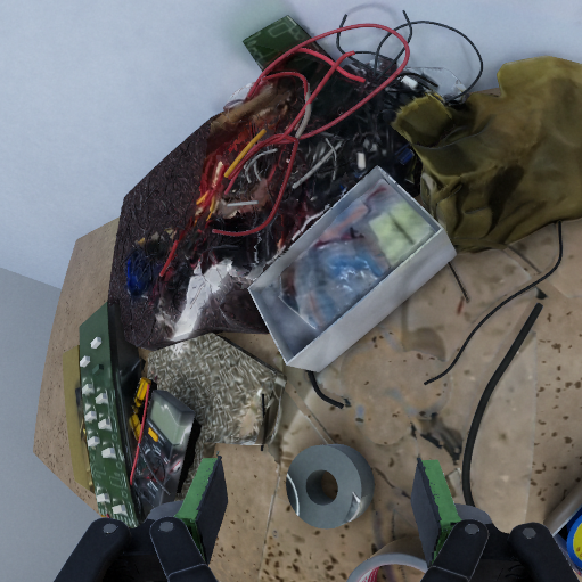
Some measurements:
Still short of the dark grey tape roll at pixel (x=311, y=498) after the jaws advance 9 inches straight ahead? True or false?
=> false
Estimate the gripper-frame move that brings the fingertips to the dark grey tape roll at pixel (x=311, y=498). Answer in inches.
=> It's 0.3 inches to the left, 5.7 inches down and 5.4 inches forward in the gripper's frame.
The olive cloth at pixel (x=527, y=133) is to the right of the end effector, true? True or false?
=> true
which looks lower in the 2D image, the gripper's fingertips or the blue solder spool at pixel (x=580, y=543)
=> In the 2D image, the blue solder spool at pixel (x=580, y=543) appears lower than the gripper's fingertips.
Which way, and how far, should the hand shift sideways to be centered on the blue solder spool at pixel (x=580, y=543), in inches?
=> That's 7.0 inches to the right.
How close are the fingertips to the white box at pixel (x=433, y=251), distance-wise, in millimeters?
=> Close to 218 millimeters.
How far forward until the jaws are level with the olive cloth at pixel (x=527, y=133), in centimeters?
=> 16.0 centimeters forward.
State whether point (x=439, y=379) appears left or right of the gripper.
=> Looks like right.
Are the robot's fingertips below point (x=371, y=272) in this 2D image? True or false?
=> True.
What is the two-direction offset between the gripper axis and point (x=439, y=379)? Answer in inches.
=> The in-plane displacement from the gripper axis to point (x=439, y=379) amounts to 4.1 inches to the right and 1.3 inches down.
